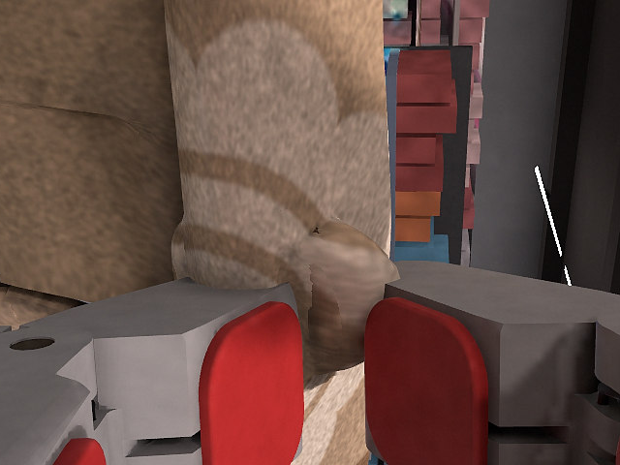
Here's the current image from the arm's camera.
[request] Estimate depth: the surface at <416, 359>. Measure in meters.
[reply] That's 0.132 meters.
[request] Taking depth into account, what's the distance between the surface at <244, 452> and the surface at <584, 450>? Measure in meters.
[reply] It's about 0.051 meters.
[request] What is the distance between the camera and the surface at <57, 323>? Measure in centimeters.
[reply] Somewhere near 12.3 centimeters.
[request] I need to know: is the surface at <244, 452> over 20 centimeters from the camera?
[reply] no
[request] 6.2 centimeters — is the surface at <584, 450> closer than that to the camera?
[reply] no
